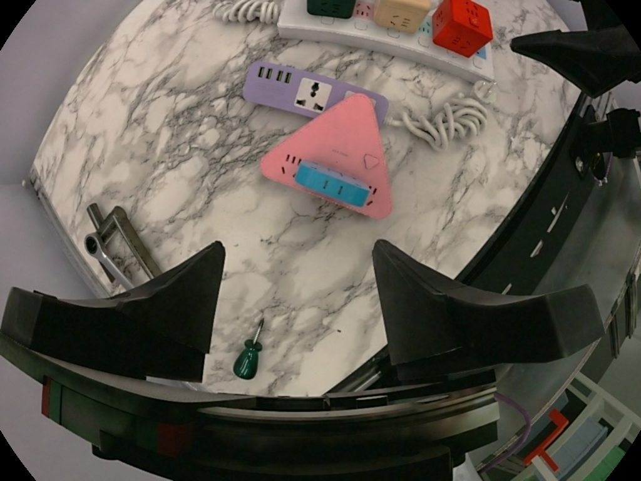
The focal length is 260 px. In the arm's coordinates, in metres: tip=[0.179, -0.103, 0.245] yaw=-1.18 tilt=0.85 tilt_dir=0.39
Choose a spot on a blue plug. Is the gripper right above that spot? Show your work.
Blue plug: at (358, 188)
Where the gripper would land: (304, 217)
Error right in the picture ~ 0.047 m
Error up in the picture ~ 0.028 m
Picture right, in the arm's axes = (cos(yaw), sin(yaw)) = (cos(-1.18), sin(-1.18)) = (0.381, -0.925)
Picture up, in the arm's axes = (-sin(yaw), cos(yaw)) = (0.925, 0.381)
Move = error right * picture right + error up * picture up = 0.047 * (0.381, -0.925) + 0.028 * (0.925, 0.381) = (0.044, -0.033) m
New position = tip + move = (0.179, -0.103) + (0.044, -0.033) = (0.223, -0.136) m
Distance to move = sqrt(0.044**2 + (-0.033)**2) = 0.055 m
Lined up (within 0.02 m)? 0.055 >= 0.02, so no
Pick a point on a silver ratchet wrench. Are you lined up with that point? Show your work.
Silver ratchet wrench: at (128, 284)
Where the gripper would land: (304, 217)
Error right in the picture ~ -0.249 m
Error up in the picture ~ -0.078 m
Picture right, in the arm's axes = (cos(yaw), sin(yaw)) = (cos(-1.18), sin(-1.18)) = (0.381, -0.925)
Picture up, in the arm's axes = (-sin(yaw), cos(yaw)) = (0.925, 0.381)
Move = error right * picture right + error up * picture up = -0.249 * (0.381, -0.925) + (-0.078) * (0.925, 0.381) = (-0.167, 0.201) m
New position = tip + move = (0.179, -0.103) + (-0.167, 0.201) = (0.012, 0.098) m
Distance to move = sqrt((-0.167)**2 + 0.201**2) = 0.261 m
Lined up (within 0.02 m)? 0.261 >= 0.02, so no
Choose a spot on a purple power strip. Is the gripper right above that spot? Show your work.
Purple power strip: at (302, 90)
Where the gripper would land: (304, 217)
Error right in the picture ~ 0.001 m
Error up in the picture ~ 0.140 m
Picture right, in the arm's axes = (cos(yaw), sin(yaw)) = (cos(-1.18), sin(-1.18)) = (0.381, -0.925)
Picture up, in the arm's axes = (-sin(yaw), cos(yaw)) = (0.925, 0.381)
Move = error right * picture right + error up * picture up = 0.001 * (0.381, -0.925) + 0.140 * (0.925, 0.381) = (0.130, 0.052) m
New position = tip + move = (0.179, -0.103) + (0.130, 0.052) = (0.309, -0.051) m
Distance to move = sqrt(0.130**2 + 0.052**2) = 0.140 m
Lined up (within 0.02 m)? 0.140 >= 0.02, so no
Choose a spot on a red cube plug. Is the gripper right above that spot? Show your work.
Red cube plug: at (458, 19)
Where the gripper would land: (304, 217)
Error right in the picture ~ 0.176 m
Error up in the picture ~ 0.233 m
Picture right, in the arm's axes = (cos(yaw), sin(yaw)) = (cos(-1.18), sin(-1.18)) = (0.381, -0.925)
Picture up, in the arm's axes = (-sin(yaw), cos(yaw)) = (0.925, 0.381)
Move = error right * picture right + error up * picture up = 0.176 * (0.381, -0.925) + 0.233 * (0.925, 0.381) = (0.283, -0.074) m
New position = tip + move = (0.179, -0.103) + (0.283, -0.074) = (0.462, -0.177) m
Distance to move = sqrt(0.283**2 + (-0.074)**2) = 0.293 m
Lined up (within 0.02 m)? 0.293 >= 0.02, so no
